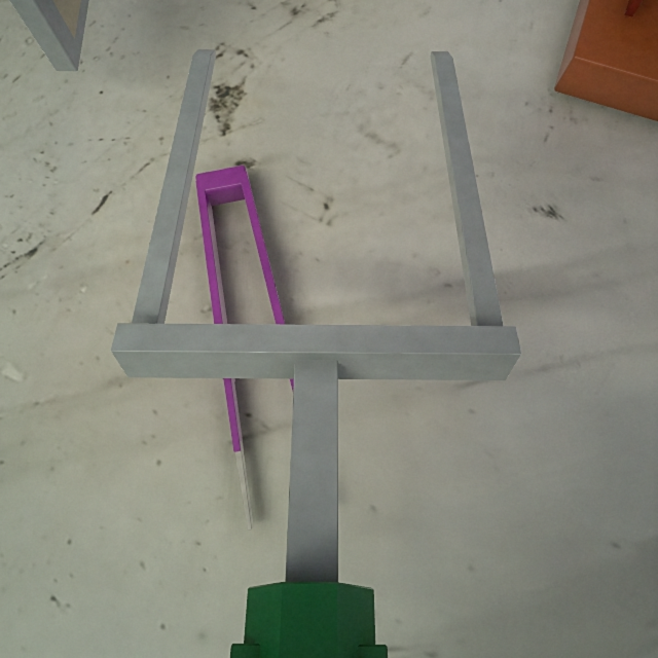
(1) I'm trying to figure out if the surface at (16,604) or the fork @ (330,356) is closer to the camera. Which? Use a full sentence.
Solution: In the depth comparison of the surface at (16,604) and the fork @ (330,356), the closer one is the fork @ (330,356).
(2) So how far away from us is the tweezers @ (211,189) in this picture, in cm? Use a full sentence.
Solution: From the viewpoint of this photo, the tweezers @ (211,189) is 23.3 cm away.
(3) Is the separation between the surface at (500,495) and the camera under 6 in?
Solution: No
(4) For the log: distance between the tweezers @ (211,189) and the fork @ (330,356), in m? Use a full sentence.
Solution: From the tweezers @ (211,189) to the fork @ (330,356) it is 0.142 m.
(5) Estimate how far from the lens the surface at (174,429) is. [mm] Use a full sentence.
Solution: The surface at (174,429) lies at roughly 221 mm from the camera.
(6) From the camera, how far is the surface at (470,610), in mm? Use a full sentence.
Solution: The surface at (470,610) is at a depth of 205 mm.
